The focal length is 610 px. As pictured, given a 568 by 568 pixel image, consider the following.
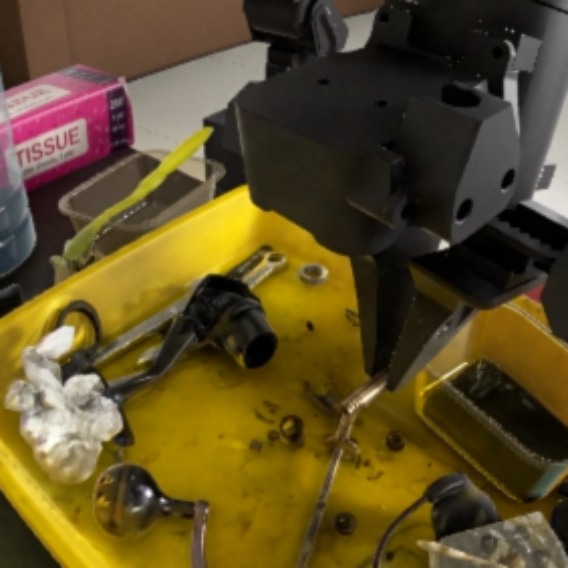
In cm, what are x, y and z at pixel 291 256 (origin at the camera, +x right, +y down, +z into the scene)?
(0.5, -1.9, 44.1)

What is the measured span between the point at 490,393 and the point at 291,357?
0.388 feet

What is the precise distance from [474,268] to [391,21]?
8.2 centimetres

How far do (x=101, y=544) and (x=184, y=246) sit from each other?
0.202m

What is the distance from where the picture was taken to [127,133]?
57.3cm

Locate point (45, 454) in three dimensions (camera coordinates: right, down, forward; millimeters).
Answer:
(-115, 79, 270)

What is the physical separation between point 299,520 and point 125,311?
0.570 ft

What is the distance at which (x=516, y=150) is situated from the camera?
13.4cm

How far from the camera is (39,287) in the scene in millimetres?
413

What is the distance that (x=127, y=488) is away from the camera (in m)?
0.249

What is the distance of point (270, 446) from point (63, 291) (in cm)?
14.9

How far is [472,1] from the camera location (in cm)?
15.6

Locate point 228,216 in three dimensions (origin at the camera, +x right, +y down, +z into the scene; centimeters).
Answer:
(-3.8, -4.7, 42.2)

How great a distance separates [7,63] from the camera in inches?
64.99

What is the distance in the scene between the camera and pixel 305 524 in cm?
27.4

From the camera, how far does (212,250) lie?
41.8 cm

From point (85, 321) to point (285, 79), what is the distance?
0.240 meters

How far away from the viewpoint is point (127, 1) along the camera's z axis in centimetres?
176.6
